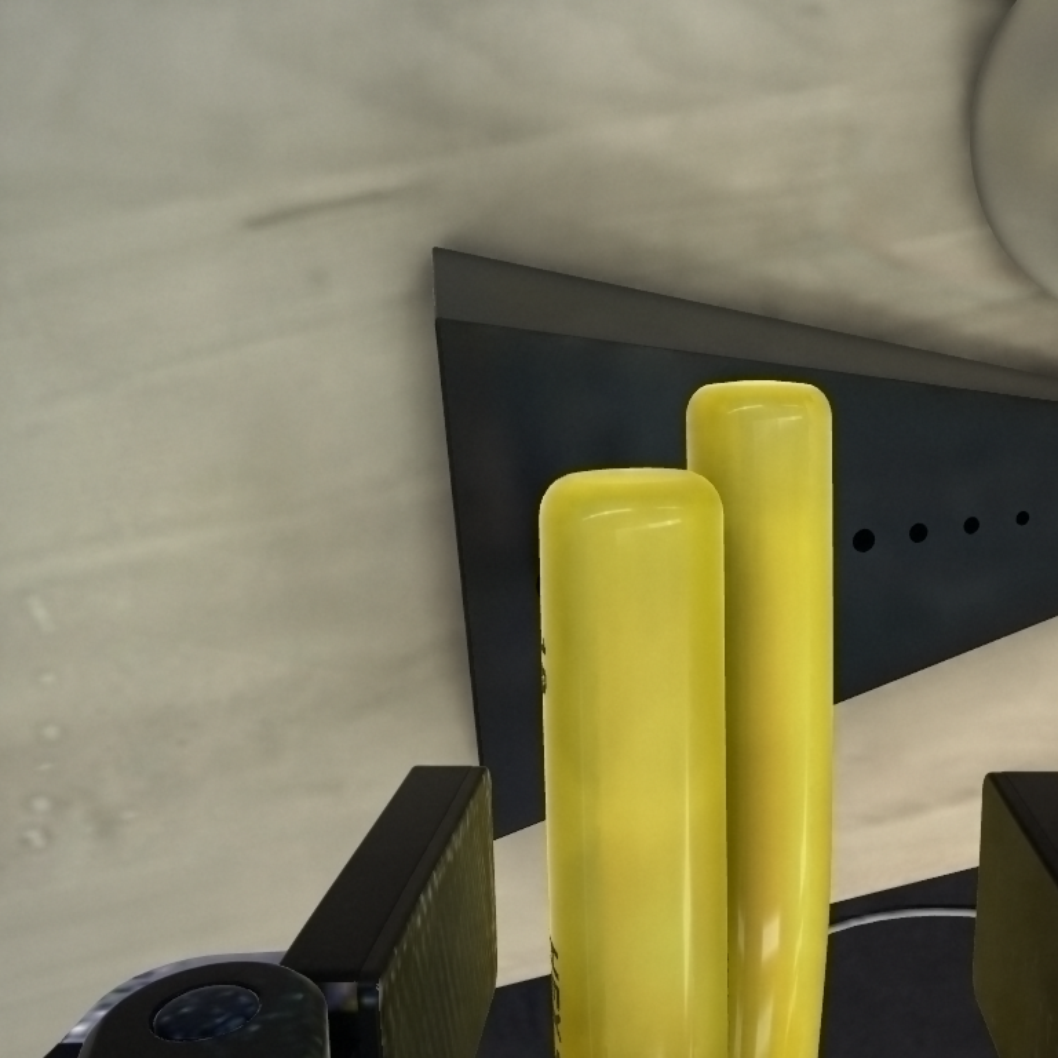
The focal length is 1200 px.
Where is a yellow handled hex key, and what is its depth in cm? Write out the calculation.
Location: (627, 890)
Opposite edges: (544, 764), (725, 762)
Apparent size = √((725 - 544)² + (764 - 762)²) = 181 px
Actual size ≈ 1.9 cm
Distance from the camera = focal length · actual size / apparent size = 1200 · 1.9 / 181 = 12.6 cm
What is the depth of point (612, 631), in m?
0.116
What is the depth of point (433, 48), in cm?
29.3
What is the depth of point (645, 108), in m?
0.304
